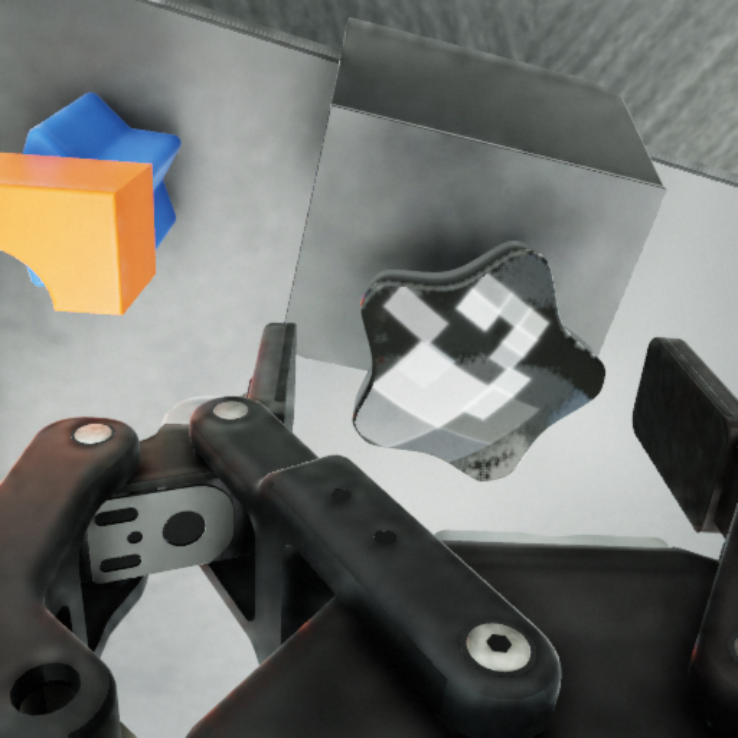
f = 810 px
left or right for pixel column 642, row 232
right
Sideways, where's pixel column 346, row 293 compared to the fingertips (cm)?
2.5 cm to the left
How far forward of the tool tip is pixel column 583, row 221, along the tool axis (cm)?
approximately 2.4 cm
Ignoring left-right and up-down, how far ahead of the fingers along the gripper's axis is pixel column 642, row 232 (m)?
approximately 0.024 m
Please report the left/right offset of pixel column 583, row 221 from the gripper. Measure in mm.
29 mm to the right
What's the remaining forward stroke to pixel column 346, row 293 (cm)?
approximately 2.6 cm
